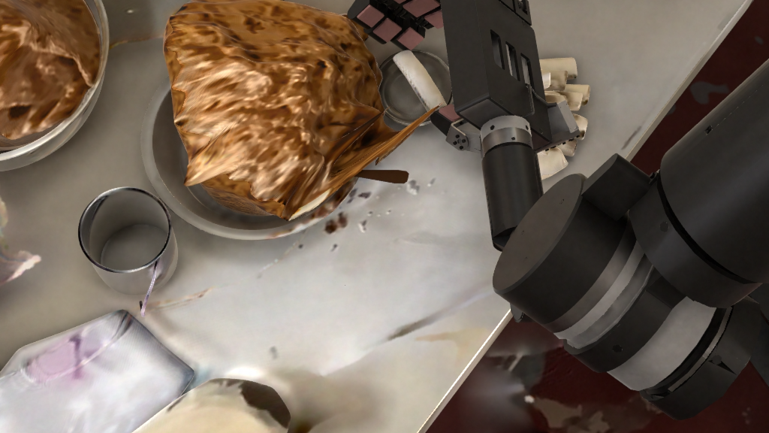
<question>For a 30 centimetres opening, is the steel cup at (x=135, y=233) narrow enough? Yes or no?</question>
<answer>Yes.</answer>
<question>How far away from the viewer does the steel cup at (x=135, y=233) sit (cm)?</question>
<answer>155</answer>
